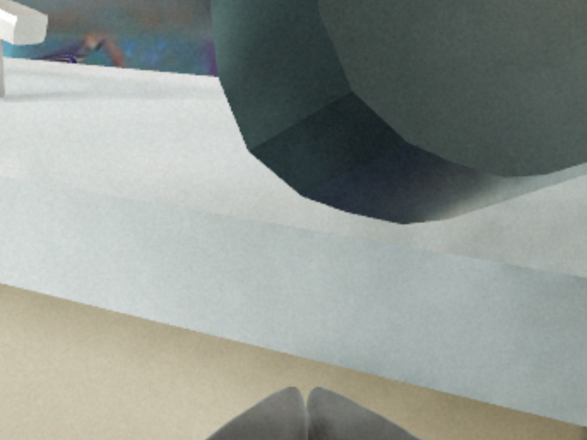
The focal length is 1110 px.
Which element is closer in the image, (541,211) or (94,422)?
(541,211)

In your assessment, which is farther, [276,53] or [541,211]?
[541,211]

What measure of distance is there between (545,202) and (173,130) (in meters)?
0.084

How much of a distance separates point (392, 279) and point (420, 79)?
0.252 feet

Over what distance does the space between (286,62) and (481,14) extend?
2.0cm

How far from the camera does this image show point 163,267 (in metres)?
0.161

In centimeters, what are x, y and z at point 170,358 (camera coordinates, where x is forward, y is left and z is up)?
(31.7, 3.5, -4.0)

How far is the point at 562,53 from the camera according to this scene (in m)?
0.084

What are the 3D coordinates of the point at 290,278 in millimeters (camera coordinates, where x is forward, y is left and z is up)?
(149, 0, -8)

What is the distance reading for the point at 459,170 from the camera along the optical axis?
0.067 metres

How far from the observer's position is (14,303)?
348 millimetres

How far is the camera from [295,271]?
14.9cm

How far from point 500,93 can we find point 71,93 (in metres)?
0.209

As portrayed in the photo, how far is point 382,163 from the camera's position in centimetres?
6.4

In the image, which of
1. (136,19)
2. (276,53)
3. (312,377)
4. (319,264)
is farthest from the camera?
(136,19)

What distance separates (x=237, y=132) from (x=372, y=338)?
0.084 m

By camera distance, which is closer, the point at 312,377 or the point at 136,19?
the point at 312,377

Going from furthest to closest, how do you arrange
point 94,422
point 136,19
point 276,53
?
point 136,19 → point 94,422 → point 276,53

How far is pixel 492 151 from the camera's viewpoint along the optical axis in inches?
2.73

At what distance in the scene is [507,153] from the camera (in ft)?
0.233

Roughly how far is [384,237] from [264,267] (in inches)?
0.72

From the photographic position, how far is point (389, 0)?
67mm

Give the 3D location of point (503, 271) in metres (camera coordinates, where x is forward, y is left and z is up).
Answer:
(0.132, -0.025, -0.006)
